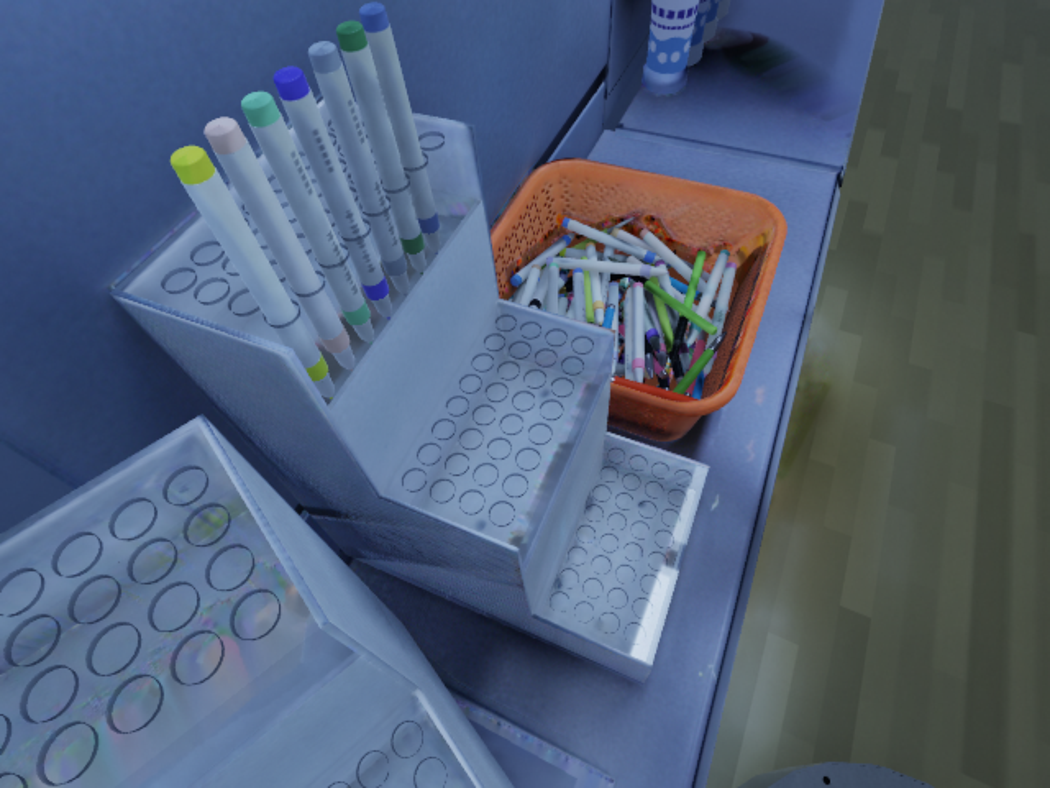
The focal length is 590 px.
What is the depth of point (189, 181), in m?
0.17
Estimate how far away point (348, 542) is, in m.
0.43
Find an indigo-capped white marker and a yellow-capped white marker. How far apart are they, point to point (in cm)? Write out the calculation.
Indigo-capped white marker: at (333, 194), depth ~ 22.7 cm
Yellow-capped white marker: at (233, 224), depth ~ 18.4 cm
Gap across the image ~ 2.9 cm
Depth gap = 22.7 - 18.4 = 4.3 cm
Distance = sqrt(gap across the image**2 + depth gap**2) = sqrt(2.9**2 + 4.3**2) = 5.2 cm
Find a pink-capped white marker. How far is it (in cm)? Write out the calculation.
Location: (284, 238)
Opposite edges: (215, 120), (310, 289)
Size in the image = sqrt((310 - 215)**2 + (289 - 120)**2) = 194 px
True size ~ 6.6 cm
Distance = focal length * true size / size in the image = 590 * 6.6 / 194 = 20.1 cm
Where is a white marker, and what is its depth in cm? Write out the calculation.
Location: (328, 76)
Opposite edges: (320, 42), (375, 210)
Size in the image = sqrt((375 - 320)**2 + (210 - 42)**2) = 177 px
True size ~ 6.5 cm
Distance = focal length * true size / size in the image = 590 * 6.5 / 177 = 21.7 cm
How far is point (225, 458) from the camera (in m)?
0.19
